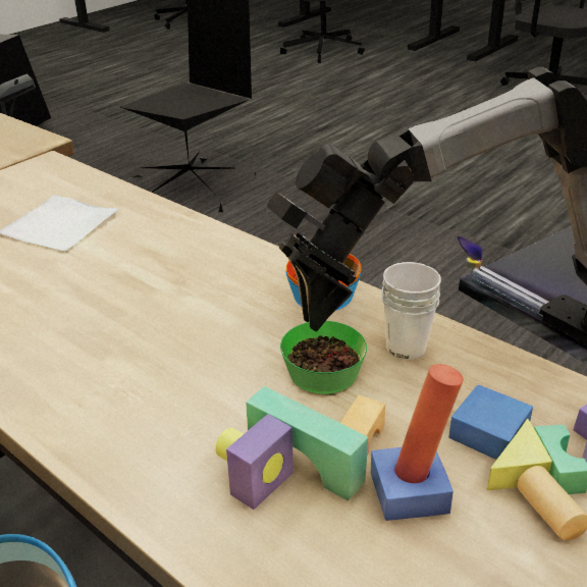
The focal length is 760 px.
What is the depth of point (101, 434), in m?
0.99
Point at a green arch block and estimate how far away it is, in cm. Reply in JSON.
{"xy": [562, 463], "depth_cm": 86.9}
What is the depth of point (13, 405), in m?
1.05
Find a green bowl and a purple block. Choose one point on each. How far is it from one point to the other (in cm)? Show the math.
Green bowl: pixel (290, 338), depth ≈ 108.9 cm
Purple block: pixel (242, 481), depth ≈ 86.7 cm
Offset across the image ≈ 16.4 cm
Depth offset = 108.9 - 86.7 = 22.2 cm
Straight-line distance = √(offset across the image² + depth offset²) = √(16.4² + 22.2²) = 27.6 cm
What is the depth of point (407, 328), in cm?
105.8
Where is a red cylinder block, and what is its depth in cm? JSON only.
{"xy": [433, 401], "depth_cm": 80.4}
